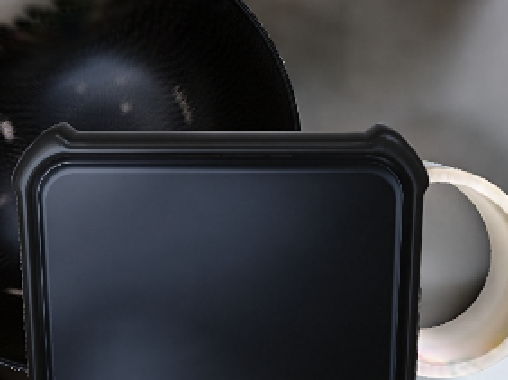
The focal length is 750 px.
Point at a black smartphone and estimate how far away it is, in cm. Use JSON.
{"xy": [218, 375], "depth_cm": 15.4}
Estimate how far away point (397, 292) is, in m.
0.150
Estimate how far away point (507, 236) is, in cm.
34.1
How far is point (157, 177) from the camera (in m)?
0.146
